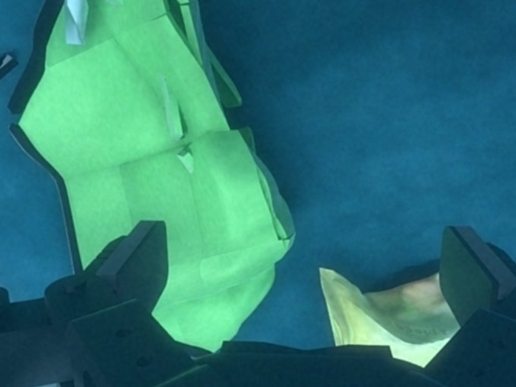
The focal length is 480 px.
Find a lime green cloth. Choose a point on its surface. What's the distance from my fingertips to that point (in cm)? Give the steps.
Where the fingertips would meet: pixel (302, 243), depth ≈ 15.4 cm
Lime green cloth: pixel (91, 109), depth ≈ 22.0 cm
Ahead = object depth - fingertip depth = 22.0 - 15.4 = 6.6 cm
Right of the fingertips ≈ -9.5 cm
Down from the fingertips ≈ -4.9 cm
Total distance = √(ahead² + right² + down²) = √(6.6² + (-9.5)² + (-4.9)²) = 12.6 cm
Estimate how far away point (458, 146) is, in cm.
24.1
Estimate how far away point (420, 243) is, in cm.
25.5
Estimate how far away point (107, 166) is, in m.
0.238
